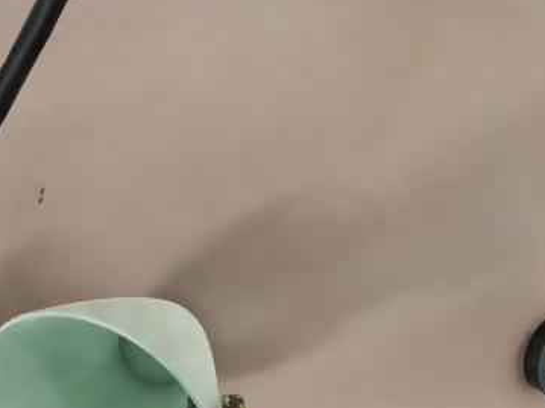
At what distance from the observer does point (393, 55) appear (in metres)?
0.21

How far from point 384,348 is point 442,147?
0.12 metres

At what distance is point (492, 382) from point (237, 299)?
170 millimetres

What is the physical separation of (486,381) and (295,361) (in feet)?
0.41

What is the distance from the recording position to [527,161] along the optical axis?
0.646ft

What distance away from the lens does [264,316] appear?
185 mm

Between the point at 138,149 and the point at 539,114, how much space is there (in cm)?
27.3

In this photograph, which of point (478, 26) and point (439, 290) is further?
point (478, 26)

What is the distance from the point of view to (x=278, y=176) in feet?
0.65

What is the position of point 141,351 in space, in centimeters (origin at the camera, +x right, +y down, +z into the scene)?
(-6.9, 8.1, 17.4)

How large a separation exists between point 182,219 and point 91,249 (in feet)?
0.20

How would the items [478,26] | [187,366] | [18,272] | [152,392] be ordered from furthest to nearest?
[478,26] > [18,272] > [152,392] > [187,366]

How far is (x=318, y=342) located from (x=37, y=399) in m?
0.14

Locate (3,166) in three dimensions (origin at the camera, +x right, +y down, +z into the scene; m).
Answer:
(-0.188, -0.029, 0.201)

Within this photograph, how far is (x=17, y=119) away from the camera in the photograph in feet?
0.68

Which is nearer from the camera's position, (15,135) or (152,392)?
(152,392)

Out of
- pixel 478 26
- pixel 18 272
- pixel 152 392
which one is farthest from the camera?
pixel 478 26

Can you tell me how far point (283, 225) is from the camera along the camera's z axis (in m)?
0.19

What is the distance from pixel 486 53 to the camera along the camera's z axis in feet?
0.69

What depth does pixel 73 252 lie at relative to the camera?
191 millimetres

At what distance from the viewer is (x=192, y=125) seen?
0.20 meters

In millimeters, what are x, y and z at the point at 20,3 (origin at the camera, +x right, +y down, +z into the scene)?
(-214, -183, 225)

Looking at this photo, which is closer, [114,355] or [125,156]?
[114,355]
